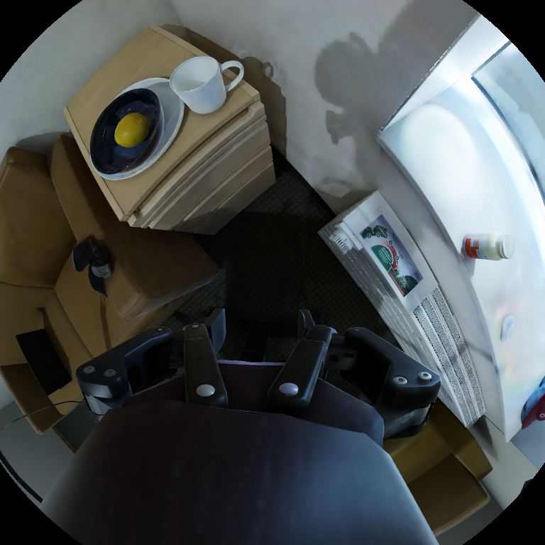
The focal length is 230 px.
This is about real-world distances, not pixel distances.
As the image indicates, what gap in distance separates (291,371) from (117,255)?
542mm

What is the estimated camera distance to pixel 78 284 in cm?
72.2

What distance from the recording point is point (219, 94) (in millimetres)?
320

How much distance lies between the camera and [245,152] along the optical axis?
1.748 feet

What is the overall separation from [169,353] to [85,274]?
933 millimetres

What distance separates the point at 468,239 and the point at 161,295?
69.0cm

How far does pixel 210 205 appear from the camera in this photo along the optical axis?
68.7 centimetres

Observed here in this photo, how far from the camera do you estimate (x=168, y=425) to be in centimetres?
2.3

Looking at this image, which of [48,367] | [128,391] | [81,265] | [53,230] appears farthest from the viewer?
[48,367]

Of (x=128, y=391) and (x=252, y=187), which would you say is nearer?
(x=128, y=391)

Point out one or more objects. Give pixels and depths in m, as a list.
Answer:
- bottle [499, 244]: 0.233 m
- yellow lemon [124, 133]: 0.306 m
- black laptop [35, 350]: 0.638 m
- white cup [205, 79]: 0.327 m

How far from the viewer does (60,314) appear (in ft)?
2.52

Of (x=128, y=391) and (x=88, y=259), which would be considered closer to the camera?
(x=128, y=391)

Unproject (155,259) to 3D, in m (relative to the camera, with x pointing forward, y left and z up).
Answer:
(0.605, 0.341, 0.038)

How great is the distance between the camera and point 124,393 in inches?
2.48

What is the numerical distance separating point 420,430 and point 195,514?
0.09 metres

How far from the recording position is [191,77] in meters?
0.31

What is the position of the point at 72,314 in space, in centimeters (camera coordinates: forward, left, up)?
(74.8, 90.6, -19.2)
